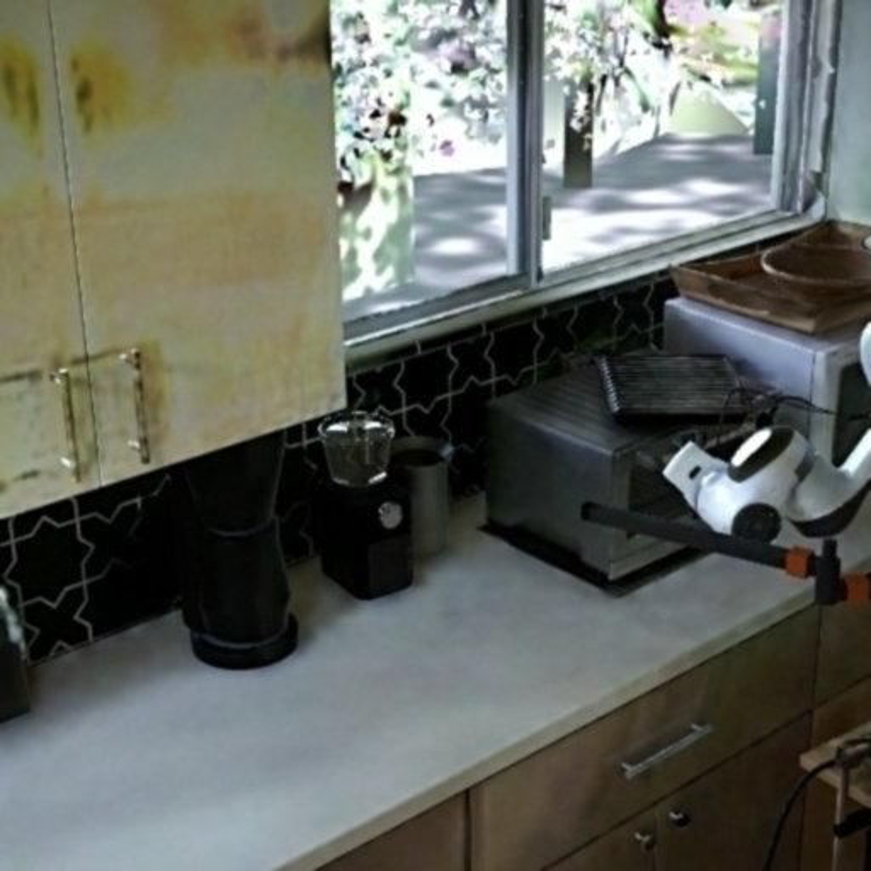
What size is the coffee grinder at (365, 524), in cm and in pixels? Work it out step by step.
Actual size ≈ 31.3 cm
Edge pixels: (359, 411), (369, 600)
Size in the image = √((369 − 359)² + (600 − 411)²) = 189 px
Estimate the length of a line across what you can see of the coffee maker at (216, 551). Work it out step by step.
Actual size ≈ 16.2 cm
Edge pixels: (177, 554), (280, 547)
Size in the image = √((280 − 177)² + (554 − 547)²) = 103 px
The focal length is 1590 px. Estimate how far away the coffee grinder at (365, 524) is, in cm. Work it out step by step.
Distance = focal length × actual size / size in the image = 1590 × 31.3 / 189 = 263.3 cm
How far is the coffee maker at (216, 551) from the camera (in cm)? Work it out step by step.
Distance = focal length × actual size / size in the image = 1590 × 16.2 / 103 = 250.1 cm
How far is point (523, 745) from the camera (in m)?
2.236
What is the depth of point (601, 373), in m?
2.762
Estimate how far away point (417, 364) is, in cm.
278.6
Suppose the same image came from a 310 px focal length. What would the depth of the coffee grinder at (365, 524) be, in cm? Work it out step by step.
Distance = focal length × actual size / size in the image = 310 × 31.3 / 189 = 51.3 cm
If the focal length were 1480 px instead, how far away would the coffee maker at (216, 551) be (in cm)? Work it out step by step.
Distance = focal length × actual size / size in the image = 1480 × 16.2 / 103 = 232.8 cm
